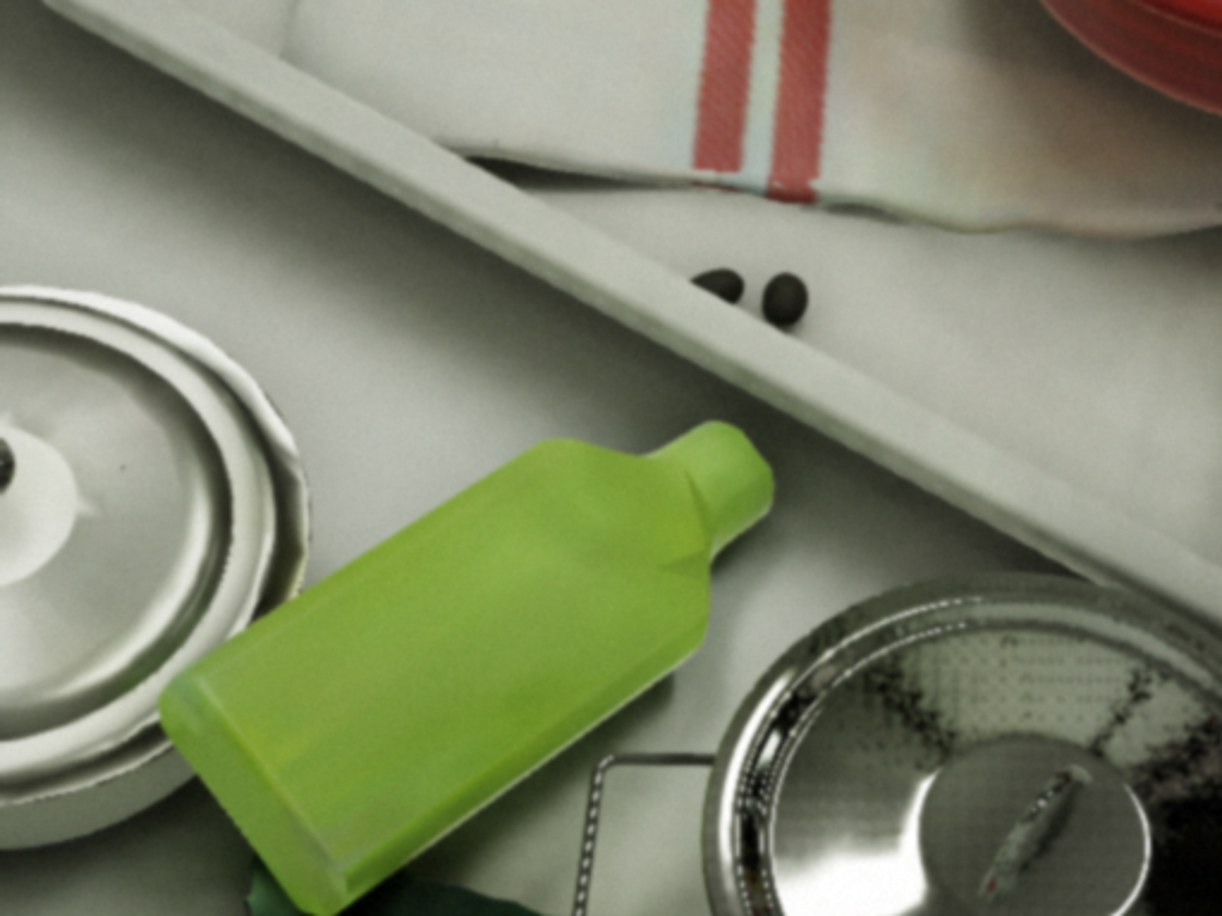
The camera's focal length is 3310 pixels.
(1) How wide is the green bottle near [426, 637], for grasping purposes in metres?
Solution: 0.043
